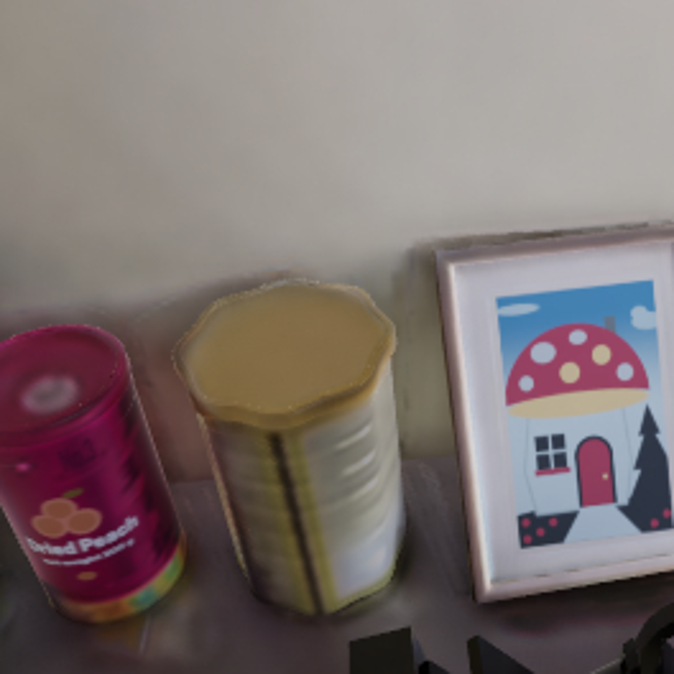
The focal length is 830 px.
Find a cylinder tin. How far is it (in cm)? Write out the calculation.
Location: (310, 527)
Edge pixels: (227, 524), (400, 476)
Apparent size = sqrt((400 - 227)^2 + (524 - 476)^2) = 180 px
True size: about 9.7 cm
Distance = focal length * true size / apparent size = 830 * 9.7 / 180 = 44.7 cm
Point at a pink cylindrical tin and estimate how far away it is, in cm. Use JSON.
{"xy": [90, 478], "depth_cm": 41.7}
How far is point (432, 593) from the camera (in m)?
0.487
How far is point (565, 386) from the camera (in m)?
0.480
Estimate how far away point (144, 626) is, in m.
0.474
